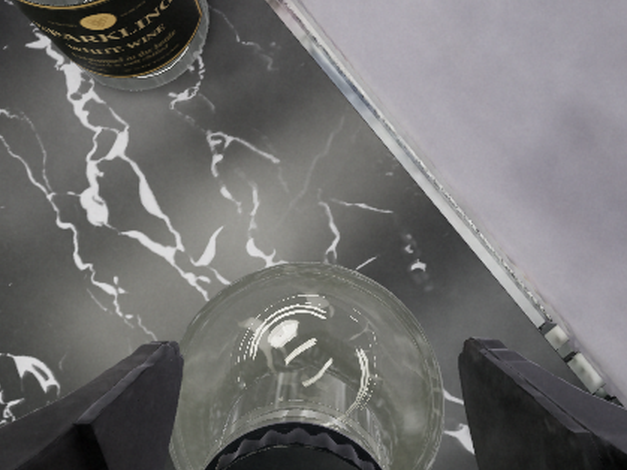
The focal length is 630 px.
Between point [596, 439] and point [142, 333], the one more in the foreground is point [596, 439].
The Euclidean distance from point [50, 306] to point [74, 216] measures five centimetres.
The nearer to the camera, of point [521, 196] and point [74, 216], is point [521, 196].
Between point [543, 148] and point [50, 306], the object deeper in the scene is point [50, 306].
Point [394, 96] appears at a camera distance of thirty-two centimetres.
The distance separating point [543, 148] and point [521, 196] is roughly six centimetres.
